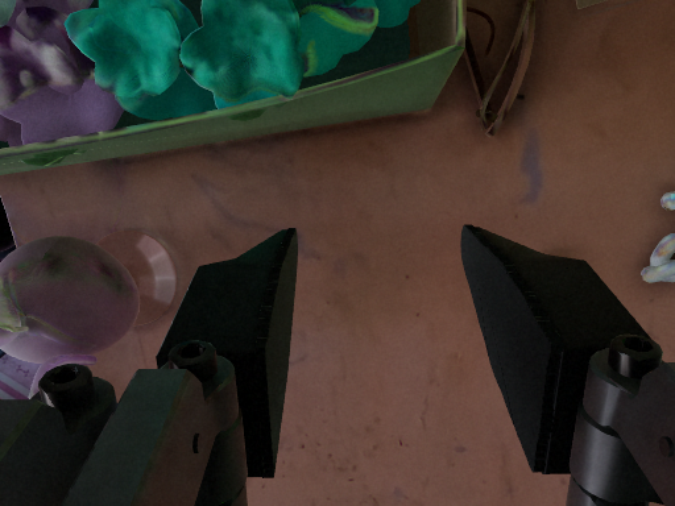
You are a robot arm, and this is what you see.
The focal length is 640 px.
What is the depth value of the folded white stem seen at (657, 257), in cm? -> 30.6
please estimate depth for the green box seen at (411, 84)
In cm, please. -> 21.6
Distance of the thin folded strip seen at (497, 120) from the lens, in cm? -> 30.2
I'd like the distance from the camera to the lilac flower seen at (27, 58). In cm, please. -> 19.9
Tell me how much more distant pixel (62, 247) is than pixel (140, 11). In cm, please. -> 6.9
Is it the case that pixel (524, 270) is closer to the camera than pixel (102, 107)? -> yes
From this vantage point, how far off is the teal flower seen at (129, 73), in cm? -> 18.5
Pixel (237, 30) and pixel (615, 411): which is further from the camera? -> pixel (237, 30)
